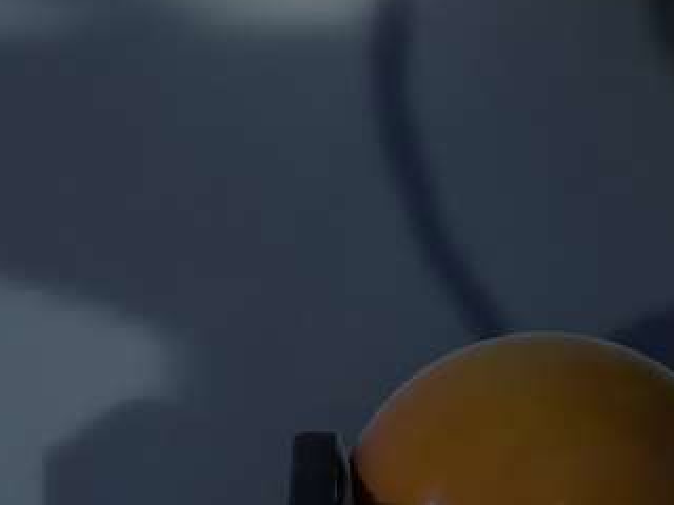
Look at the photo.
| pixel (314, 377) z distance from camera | 8.6 inches |
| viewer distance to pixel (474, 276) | 8.5 inches |
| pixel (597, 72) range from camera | 8.2 inches |
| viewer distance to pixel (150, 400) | 8.6 inches |
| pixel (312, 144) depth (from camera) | 8.2 inches |
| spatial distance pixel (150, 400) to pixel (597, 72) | 4.3 inches |
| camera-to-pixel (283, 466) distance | 8.8 inches |
